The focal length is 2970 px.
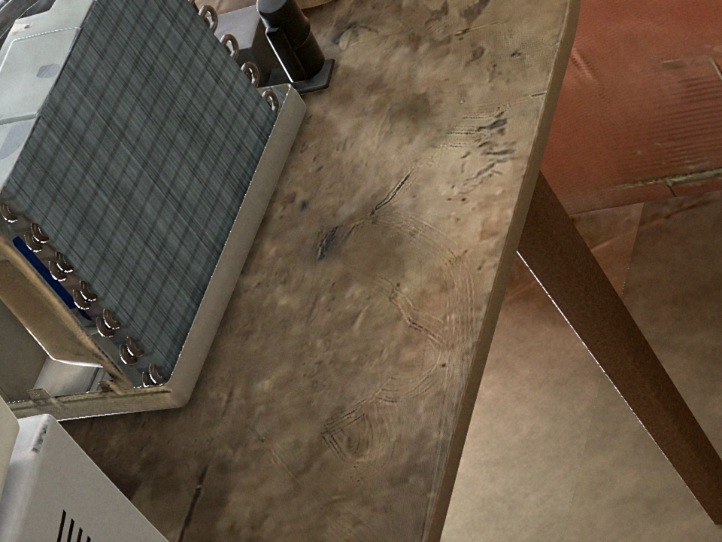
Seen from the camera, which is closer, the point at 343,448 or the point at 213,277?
the point at 343,448

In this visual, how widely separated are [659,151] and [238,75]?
1063 millimetres

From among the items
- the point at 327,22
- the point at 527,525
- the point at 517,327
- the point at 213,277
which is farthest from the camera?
the point at 517,327

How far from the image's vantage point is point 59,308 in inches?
110.14

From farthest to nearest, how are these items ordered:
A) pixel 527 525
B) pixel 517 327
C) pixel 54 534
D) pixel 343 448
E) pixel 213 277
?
pixel 517 327 → pixel 527 525 → pixel 213 277 → pixel 343 448 → pixel 54 534

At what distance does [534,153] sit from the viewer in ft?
9.430

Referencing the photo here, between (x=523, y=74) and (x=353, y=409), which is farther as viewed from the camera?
(x=523, y=74)

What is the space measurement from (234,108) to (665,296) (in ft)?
3.419

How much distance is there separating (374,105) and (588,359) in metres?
0.908

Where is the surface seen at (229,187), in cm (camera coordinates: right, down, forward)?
(-13.3, -8.4, 298.0)

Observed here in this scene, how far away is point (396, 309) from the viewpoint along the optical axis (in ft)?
9.228

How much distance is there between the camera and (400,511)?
8.602ft

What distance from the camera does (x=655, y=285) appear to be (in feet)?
12.811

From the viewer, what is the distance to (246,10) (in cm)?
319.2

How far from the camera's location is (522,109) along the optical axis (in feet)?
9.594

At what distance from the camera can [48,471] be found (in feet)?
8.095

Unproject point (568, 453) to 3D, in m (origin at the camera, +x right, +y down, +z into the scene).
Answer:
(0.264, 0.231, 3.767)

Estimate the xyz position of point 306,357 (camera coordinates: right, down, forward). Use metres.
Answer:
(-0.052, 0.083, 2.832)

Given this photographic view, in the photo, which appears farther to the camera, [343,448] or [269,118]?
[269,118]

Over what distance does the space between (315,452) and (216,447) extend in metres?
0.122

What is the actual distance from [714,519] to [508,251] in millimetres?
876

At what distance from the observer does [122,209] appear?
2835 millimetres

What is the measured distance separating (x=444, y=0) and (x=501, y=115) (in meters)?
0.229
